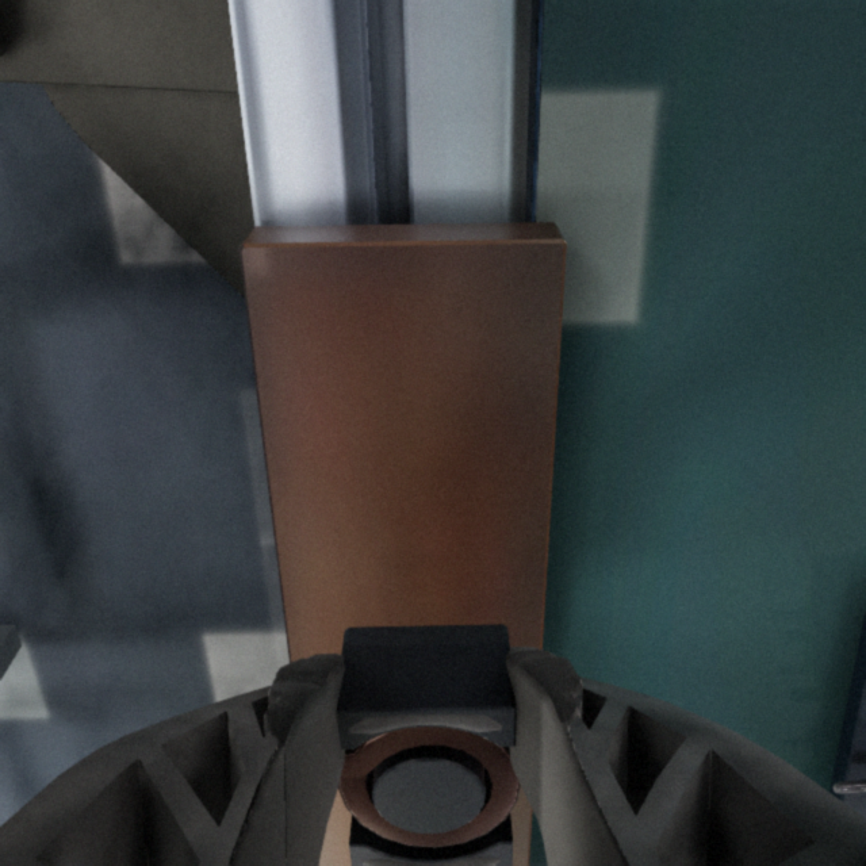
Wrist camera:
Right now, the brown strip seen at (x=348, y=397) is 2 inches from the gripper tips.
